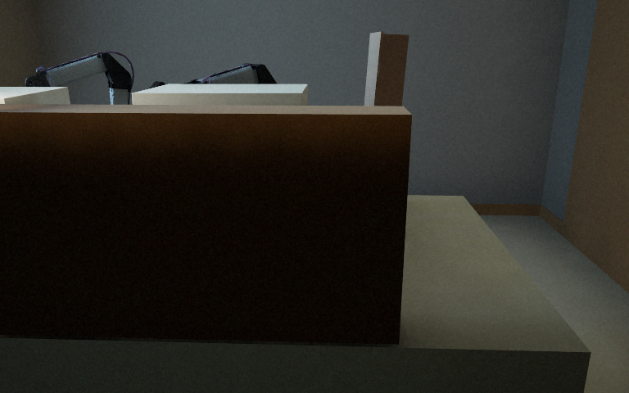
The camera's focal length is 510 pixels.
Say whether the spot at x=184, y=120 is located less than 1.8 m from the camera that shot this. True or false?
True.

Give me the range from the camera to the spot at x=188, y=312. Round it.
0.93 m.

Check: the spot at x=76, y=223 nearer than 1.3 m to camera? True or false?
True.

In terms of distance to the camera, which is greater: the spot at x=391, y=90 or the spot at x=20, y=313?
The spot at x=391, y=90.

